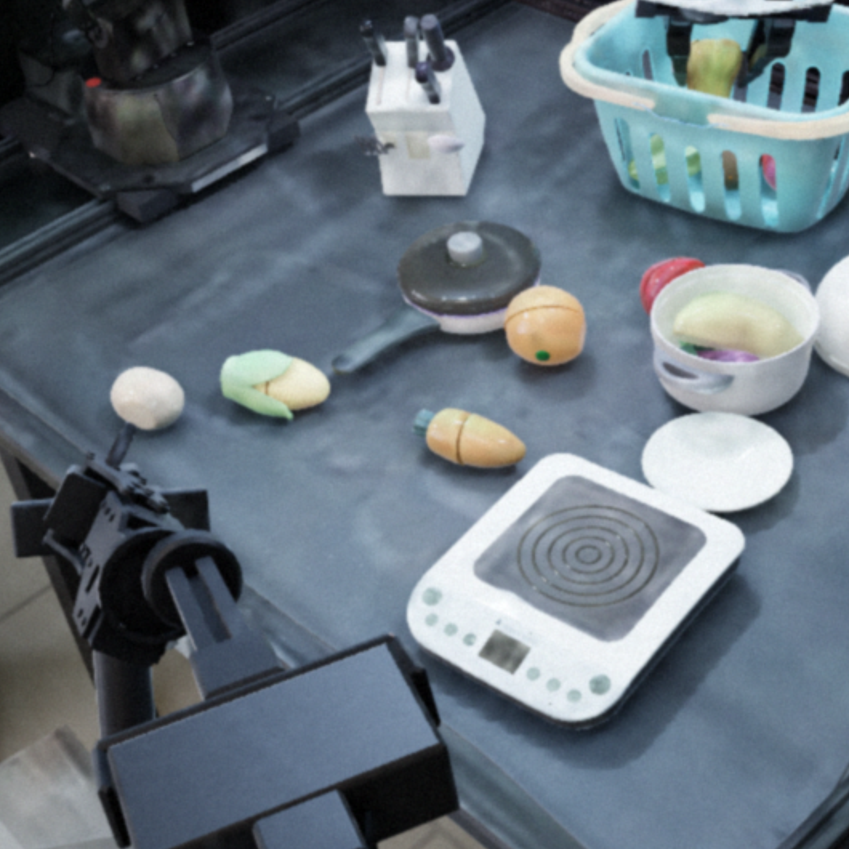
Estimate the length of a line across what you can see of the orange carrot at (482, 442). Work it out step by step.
Actual size ≈ 8.5 cm
Edge pixels: (413, 425), (525, 453)
Apparent size = √((525 - 413)² + (453 - 425)²) = 115 px
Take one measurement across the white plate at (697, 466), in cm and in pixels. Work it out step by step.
Actual size ≈ 10.0 cm
Edge pixels: (642, 462), (792, 462)
Apparent size = 792 - 642 = 150 px
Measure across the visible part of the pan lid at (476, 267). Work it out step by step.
Actual size ≈ 11.3 cm
Edge pixels: (397, 267), (541, 267)
Apparent size = 541 - 397 = 144 px
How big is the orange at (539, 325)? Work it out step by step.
Actual size ≈ 6.0 cm
Edge pixels: (504, 325), (586, 325)
Apparent size = 586 - 504 = 82 px
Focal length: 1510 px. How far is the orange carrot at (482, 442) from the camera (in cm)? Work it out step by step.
Distance = focal length · actual size / apparent size = 1510 · 8.5 / 115 = 111.6 cm
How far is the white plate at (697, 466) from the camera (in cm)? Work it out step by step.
Distance = focal length · actual size / apparent size = 1510 · 10.0 / 150 = 100.7 cm
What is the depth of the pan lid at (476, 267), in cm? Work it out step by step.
Distance = focal length · actual size / apparent size = 1510 · 11.3 / 144 = 118.5 cm
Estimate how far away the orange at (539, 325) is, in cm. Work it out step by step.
Distance = focal length · actual size / apparent size = 1510 · 6.0 / 82 = 110.5 cm
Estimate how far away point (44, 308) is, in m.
1.281
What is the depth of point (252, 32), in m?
1.601
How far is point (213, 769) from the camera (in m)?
0.435
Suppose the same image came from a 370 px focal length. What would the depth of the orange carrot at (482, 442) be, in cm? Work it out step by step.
Distance = focal length · actual size / apparent size = 370 · 8.5 / 115 = 27.3 cm
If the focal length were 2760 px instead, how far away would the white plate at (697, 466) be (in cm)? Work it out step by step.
Distance = focal length · actual size / apparent size = 2760 · 10.0 / 150 = 184.0 cm
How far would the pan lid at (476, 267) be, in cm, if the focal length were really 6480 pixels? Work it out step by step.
Distance = focal length · actual size / apparent size = 6480 · 11.3 / 144 = 508.5 cm
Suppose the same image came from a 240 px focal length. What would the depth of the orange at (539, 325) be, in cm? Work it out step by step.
Distance = focal length · actual size / apparent size = 240 · 6.0 / 82 = 17.6 cm
